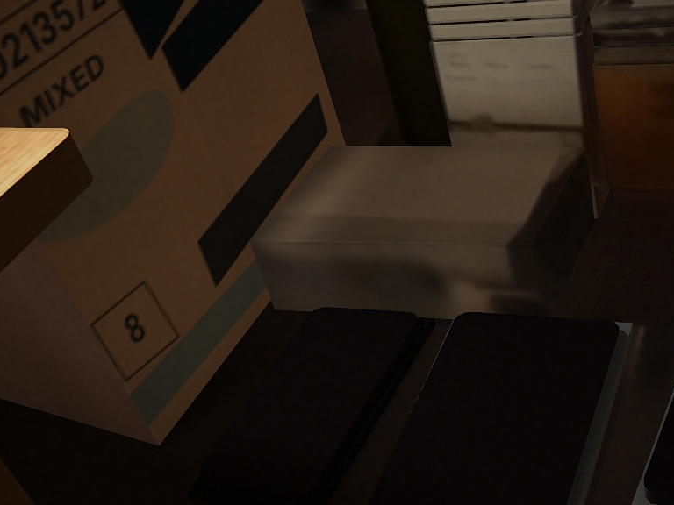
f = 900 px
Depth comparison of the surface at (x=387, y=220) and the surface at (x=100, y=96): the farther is the surface at (x=387, y=220).
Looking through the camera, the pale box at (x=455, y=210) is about 522 millimeters away.
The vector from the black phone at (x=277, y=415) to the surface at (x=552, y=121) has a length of 239 millimeters.
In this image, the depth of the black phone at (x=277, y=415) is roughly 496 millimeters.
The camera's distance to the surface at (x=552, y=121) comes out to 542 millimeters.
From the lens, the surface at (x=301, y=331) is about 546 millimeters away.
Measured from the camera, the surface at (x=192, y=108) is 518 millimeters away.
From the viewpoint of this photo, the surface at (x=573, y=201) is 531 millimeters away.
